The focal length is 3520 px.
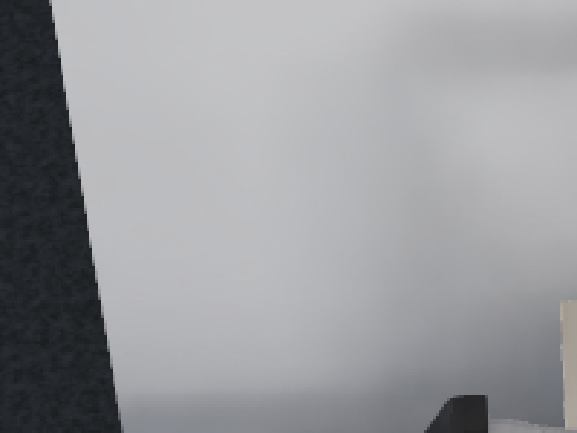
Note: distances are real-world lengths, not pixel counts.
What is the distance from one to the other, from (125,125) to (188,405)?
346 mm

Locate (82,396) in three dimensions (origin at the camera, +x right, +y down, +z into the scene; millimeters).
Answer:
(-216, 189, 3680)

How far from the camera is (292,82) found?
2.587m

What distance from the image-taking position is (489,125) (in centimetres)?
261.9

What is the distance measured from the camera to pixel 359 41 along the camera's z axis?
100.50 inches

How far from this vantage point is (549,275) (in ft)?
9.024

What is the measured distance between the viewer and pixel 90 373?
369.9 cm

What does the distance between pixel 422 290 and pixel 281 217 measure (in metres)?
0.139

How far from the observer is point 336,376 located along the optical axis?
285.5cm

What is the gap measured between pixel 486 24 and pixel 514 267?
0.275m

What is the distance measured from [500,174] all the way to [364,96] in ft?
0.440

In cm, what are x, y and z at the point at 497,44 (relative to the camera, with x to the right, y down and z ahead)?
(15.2, -12.4, 255.2)

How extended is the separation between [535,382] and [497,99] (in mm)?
342

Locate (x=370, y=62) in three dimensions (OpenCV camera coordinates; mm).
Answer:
(60, -113, 2569)

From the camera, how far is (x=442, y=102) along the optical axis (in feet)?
8.531

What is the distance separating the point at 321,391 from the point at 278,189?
0.253 m

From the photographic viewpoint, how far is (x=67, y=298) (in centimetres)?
376.7

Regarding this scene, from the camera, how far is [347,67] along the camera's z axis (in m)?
2.574
